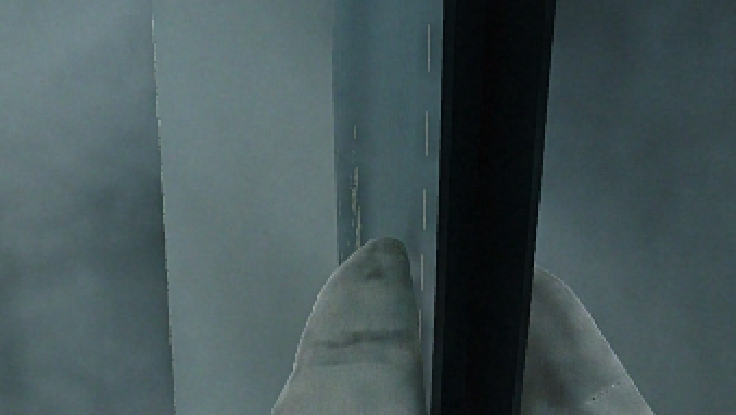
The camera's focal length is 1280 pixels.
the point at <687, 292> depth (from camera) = 32.3 centimeters
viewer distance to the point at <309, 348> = 10.6 centimeters
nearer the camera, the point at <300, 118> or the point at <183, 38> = the point at <300, 118>
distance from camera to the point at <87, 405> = 66.6 centimeters
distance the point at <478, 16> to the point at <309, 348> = 3.6 centimeters
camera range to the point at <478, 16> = 8.1 centimeters
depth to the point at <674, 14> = 30.1 centimeters
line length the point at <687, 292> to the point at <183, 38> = 29.2 centimeters
